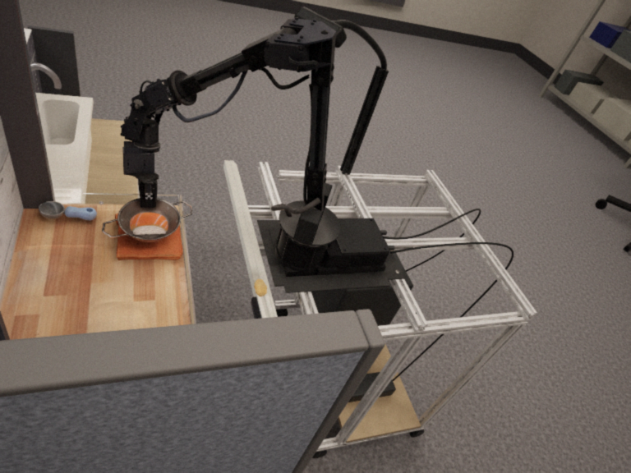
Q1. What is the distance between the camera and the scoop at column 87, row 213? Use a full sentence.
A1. The range from the camera to the scoop at column 87, row 213 is 0.74m.

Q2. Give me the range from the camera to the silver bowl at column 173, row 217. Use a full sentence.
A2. Judging by eye, the silver bowl at column 173, row 217 is 0.75m from the camera.

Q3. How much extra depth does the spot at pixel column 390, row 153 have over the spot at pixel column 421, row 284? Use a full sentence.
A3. The offset in depth of the spot at pixel column 390, row 153 relative to the spot at pixel column 421, row 284 is 0.68m.

